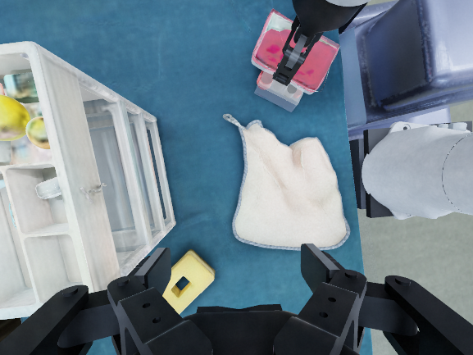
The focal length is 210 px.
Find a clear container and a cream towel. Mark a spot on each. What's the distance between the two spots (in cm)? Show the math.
Clear container: pixel (279, 95), depth ≈ 37.5 cm
Cream towel: pixel (280, 207), depth ≈ 39.5 cm
Gap across the image ≈ 19.9 cm
Depth gap = 39.5 - 37.5 = 2.0 cm
Total distance = √(gap across the image² + depth gap²) = √(19.9² + 2.0²) = 20.0 cm
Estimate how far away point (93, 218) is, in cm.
18.4
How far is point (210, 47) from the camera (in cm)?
39.2
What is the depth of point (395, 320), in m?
0.09
